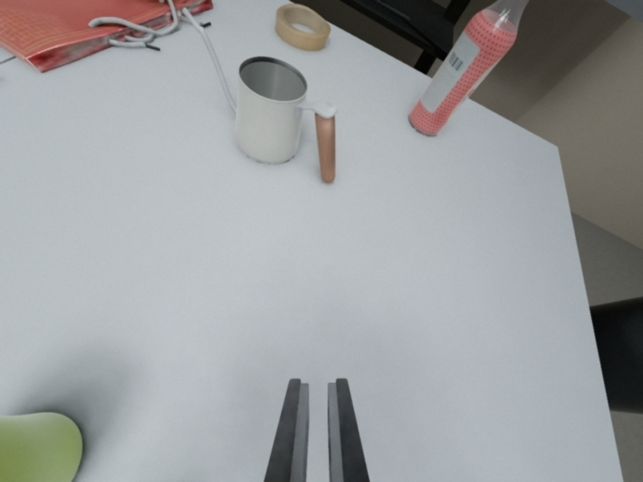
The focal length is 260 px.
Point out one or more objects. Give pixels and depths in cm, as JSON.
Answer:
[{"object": "red bottle", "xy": [441, 96], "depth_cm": 38.7}, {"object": "tan tape roll", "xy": [299, 40], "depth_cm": 44.7}, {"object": "white cylindrical container", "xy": [286, 87], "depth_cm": 30.8}]

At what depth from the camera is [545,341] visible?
320 mm

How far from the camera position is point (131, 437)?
18.3 cm

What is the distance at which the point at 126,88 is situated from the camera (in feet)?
1.042

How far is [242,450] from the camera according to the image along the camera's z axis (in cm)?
19.6

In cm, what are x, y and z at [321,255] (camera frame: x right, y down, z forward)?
(0.0, 1.6, 28.8)

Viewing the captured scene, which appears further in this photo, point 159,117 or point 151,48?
point 151,48

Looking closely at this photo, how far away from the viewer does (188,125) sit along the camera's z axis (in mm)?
319

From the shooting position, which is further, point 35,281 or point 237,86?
point 237,86

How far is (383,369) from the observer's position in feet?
0.824

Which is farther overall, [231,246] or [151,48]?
[151,48]

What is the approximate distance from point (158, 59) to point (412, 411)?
0.527 metres

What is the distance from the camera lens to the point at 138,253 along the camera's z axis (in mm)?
237

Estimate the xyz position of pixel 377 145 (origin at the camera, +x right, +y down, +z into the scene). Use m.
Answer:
(0.088, -0.149, 0.400)

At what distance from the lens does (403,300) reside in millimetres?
291

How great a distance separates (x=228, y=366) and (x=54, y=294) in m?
0.152

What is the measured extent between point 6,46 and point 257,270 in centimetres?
37.7

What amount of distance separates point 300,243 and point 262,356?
0.395 feet
